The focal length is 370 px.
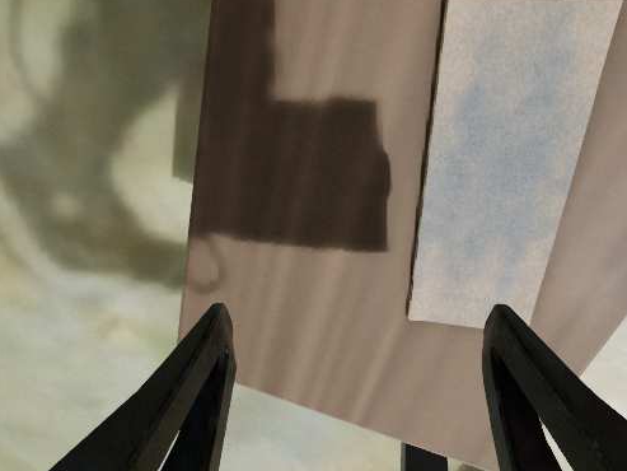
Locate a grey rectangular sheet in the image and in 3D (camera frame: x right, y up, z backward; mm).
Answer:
(529, 112), at (91, 52, -150)

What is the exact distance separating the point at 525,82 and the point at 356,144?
0.075 metres

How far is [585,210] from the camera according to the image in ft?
0.535

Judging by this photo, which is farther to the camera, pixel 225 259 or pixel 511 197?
pixel 225 259

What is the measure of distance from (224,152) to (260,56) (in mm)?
50

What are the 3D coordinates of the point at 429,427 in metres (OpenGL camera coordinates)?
(0.076, -0.125, -0.237)

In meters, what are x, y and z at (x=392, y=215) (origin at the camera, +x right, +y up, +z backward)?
(0.040, 0.010, -0.187)

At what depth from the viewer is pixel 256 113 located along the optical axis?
0.601 ft

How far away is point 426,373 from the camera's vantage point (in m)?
0.220

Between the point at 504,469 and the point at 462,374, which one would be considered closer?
the point at 504,469

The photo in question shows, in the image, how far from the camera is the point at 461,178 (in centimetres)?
16.7

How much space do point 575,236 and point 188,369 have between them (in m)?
0.176

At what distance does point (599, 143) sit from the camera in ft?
0.496

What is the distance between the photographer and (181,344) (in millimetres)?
97

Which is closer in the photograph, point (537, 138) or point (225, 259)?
point (537, 138)

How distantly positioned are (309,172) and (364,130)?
3.4cm

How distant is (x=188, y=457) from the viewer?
0.100 metres

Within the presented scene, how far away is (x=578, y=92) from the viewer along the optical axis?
14.2 centimetres
